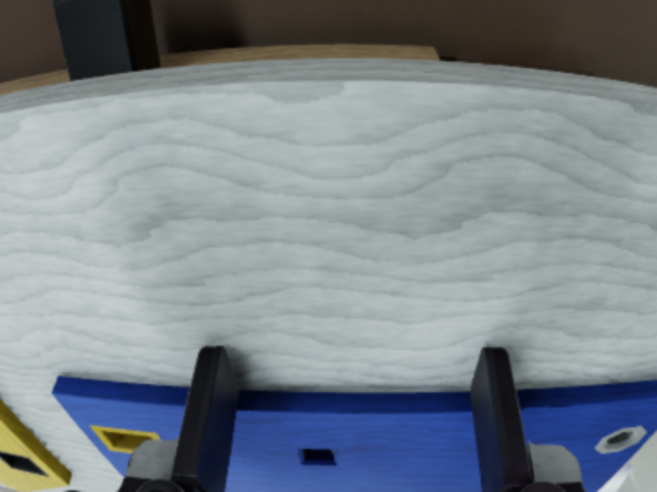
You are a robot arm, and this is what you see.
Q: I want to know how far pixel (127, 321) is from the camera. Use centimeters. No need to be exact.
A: Roughly 12 centimeters.
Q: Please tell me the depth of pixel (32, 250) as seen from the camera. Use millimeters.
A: Its depth is about 102 millimeters.
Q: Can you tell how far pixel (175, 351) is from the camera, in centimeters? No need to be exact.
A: Depth: 12 centimeters.
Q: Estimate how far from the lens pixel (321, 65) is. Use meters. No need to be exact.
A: Estimated at 0.08 meters.
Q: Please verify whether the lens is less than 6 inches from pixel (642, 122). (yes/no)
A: Yes.
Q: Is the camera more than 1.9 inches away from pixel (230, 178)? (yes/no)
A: Yes.
